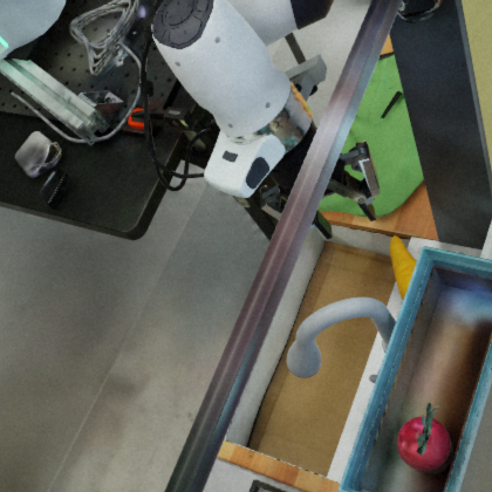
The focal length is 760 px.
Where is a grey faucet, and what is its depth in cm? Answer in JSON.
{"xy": [308, 366], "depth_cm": 80.3}
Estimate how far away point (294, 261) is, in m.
0.46
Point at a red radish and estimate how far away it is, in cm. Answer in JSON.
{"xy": [418, 432], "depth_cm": 71.1}
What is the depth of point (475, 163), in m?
0.77
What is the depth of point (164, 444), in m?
1.63
